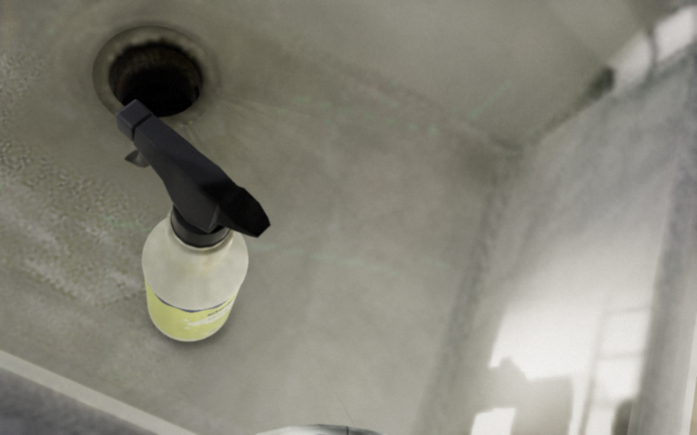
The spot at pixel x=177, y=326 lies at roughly 44.7 cm from the camera.
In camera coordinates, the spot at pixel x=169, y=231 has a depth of 34.2 cm.
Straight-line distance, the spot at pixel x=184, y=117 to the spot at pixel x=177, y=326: 21.4 cm.
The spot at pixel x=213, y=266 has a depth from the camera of 37.4 cm.
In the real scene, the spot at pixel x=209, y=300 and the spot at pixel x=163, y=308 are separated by 4.5 cm, point to point.
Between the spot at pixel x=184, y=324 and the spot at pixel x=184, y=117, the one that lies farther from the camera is the spot at pixel x=184, y=117.
